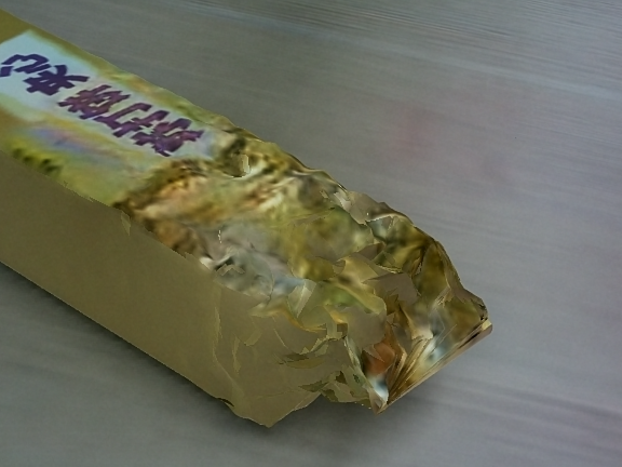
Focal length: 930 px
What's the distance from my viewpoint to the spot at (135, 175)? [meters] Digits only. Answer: 0.248
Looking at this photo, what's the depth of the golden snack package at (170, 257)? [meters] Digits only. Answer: 0.231
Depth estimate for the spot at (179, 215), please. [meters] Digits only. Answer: 0.238
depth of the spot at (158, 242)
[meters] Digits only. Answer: 0.232
